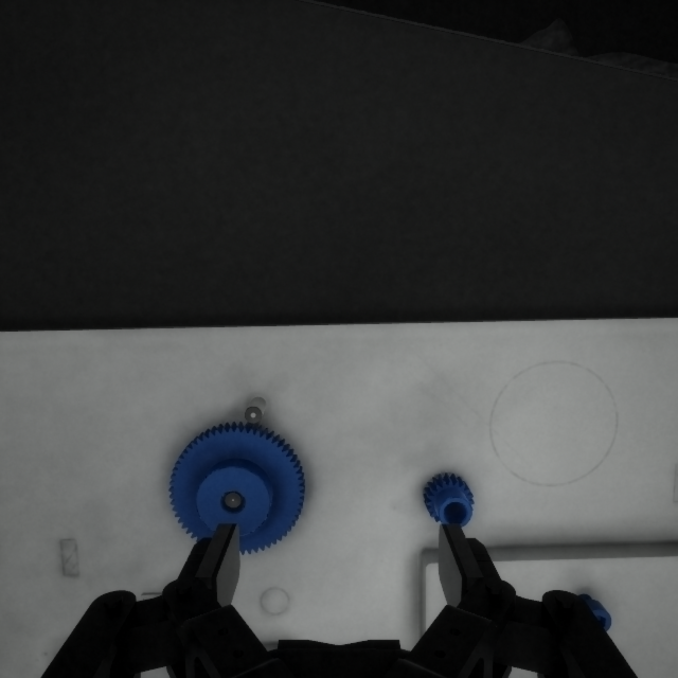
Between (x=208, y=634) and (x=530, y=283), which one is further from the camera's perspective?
(x=530, y=283)

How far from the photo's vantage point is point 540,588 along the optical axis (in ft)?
0.88

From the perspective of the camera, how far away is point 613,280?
0.27 m

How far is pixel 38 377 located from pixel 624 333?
0.28 m

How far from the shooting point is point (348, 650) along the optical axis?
140 mm

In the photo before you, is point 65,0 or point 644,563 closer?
point 65,0

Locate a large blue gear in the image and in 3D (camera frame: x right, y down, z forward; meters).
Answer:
[202, 468], at (-0.063, 0.060, 0.260)

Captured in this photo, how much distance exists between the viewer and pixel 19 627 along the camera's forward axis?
11.03 inches

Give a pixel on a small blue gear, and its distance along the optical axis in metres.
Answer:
(444,492), 0.261 metres

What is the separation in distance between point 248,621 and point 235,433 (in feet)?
0.33

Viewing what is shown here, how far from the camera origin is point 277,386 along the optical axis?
10.46 inches

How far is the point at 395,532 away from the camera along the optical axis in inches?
10.91

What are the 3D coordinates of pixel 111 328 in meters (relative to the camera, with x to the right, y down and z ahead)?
(-0.106, -0.005, 0.263)

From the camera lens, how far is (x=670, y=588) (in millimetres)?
269

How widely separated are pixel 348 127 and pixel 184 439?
0.16 metres

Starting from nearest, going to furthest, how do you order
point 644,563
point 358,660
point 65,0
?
point 358,660, point 65,0, point 644,563

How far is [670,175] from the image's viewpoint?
26.2 centimetres

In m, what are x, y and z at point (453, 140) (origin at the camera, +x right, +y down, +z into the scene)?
(0.053, -0.091, 0.258)

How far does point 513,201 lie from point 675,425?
0.13 metres
